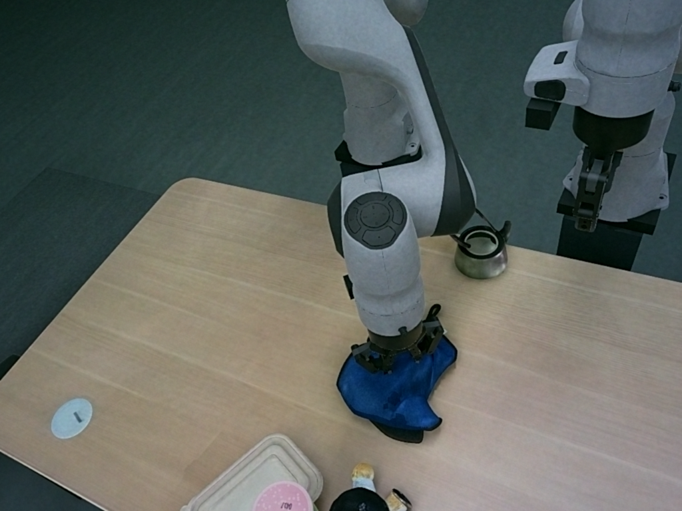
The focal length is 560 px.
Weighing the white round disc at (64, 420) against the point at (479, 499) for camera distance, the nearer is the point at (479, 499).
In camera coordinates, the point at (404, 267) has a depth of 616 mm.
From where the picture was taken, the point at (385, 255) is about 595 mm away.
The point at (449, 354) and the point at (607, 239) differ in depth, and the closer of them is the point at (449, 354).
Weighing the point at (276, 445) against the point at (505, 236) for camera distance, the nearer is the point at (276, 445).
